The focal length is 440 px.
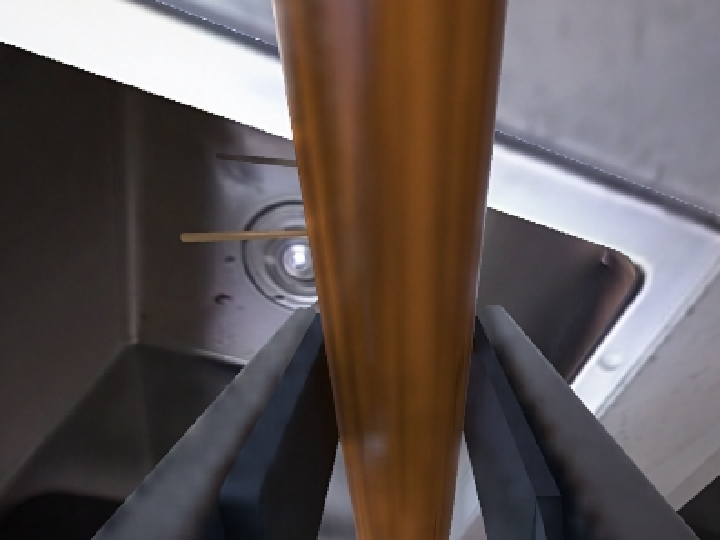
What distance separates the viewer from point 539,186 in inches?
6.28

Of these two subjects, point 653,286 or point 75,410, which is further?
point 75,410

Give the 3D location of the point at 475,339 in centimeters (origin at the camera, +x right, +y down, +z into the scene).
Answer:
(1.7, 1.0, 6.2)

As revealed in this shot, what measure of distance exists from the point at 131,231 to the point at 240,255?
8.9 centimetres

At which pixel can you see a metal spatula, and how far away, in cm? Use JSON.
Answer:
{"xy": [371, 102], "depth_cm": 3.8}

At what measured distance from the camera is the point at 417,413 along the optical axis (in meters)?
0.057

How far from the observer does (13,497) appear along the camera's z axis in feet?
1.080

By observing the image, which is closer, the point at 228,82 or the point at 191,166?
the point at 228,82

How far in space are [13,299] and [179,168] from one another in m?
0.147

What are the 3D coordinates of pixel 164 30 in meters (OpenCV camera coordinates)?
(-0.055, -0.069, 0.152)

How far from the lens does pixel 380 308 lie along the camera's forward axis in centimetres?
4.9

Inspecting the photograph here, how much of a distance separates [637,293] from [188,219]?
0.353 meters

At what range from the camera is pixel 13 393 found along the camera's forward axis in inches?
12.84

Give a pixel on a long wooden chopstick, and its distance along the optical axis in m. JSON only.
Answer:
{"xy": [222, 237], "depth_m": 0.403}

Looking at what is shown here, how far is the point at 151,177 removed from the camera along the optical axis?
1.298ft

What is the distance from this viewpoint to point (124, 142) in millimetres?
380

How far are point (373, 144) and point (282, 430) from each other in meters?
0.027

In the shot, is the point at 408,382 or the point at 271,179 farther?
the point at 271,179

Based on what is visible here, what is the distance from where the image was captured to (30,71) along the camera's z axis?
28.5cm
